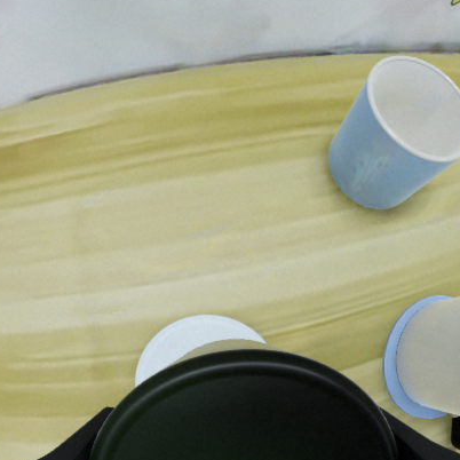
Relative to the end effector, the blue round coaster at column 405, row 401 falls on the right.
The approach-axis offset between the TCP and the blue round coaster at column 405, row 401 is 9.1 cm.
Relative to the end effector, the blue mug at column 387, row 135 falls on the right.
